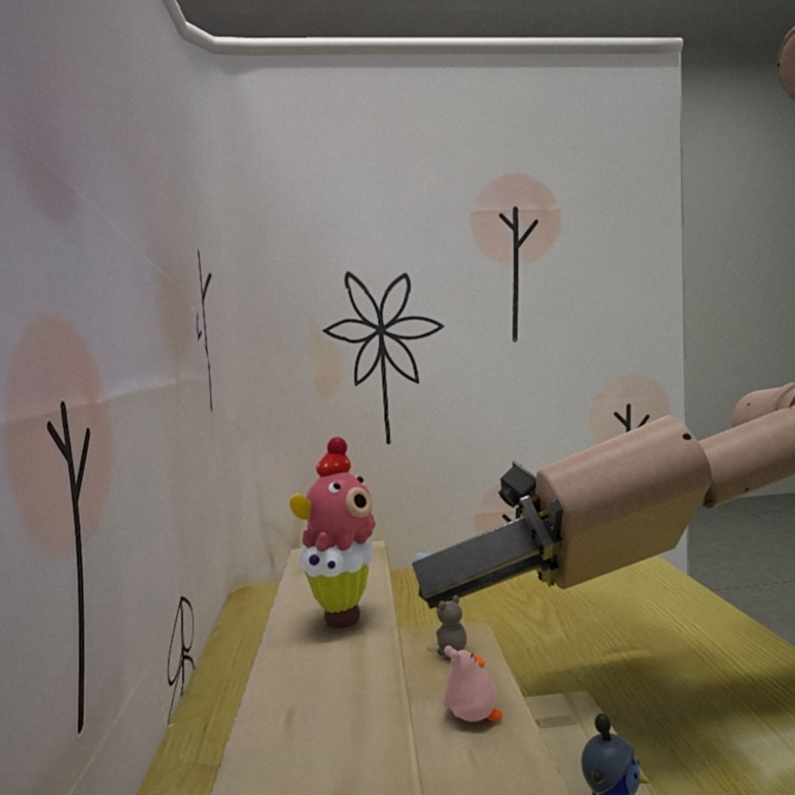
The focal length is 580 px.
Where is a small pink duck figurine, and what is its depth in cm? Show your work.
Pixel: (475, 692)
Endpoints: (446, 683), (493, 684)
Apparent size = √((493 - 446)² + (684 - 683)²) = 47 px
Real size ≈ 2.3 cm
Depth = focal length · real size / apparent size = 580 · 2.3 / 47 = 28.4 cm
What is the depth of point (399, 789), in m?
0.165
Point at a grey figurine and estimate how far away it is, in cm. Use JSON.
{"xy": [449, 631], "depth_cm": 33.9}
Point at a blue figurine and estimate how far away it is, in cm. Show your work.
Pixel: (604, 771)
Endpoints: (581, 769), (633, 746)
Apparent size = √((633 - 581)² + (769 - 746)²) = 57 px
Real size ≈ 2.7 cm
Depth = focal length · real size / apparent size = 580 · 2.7 / 57 = 27.5 cm
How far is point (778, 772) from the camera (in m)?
0.377
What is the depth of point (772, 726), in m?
0.421
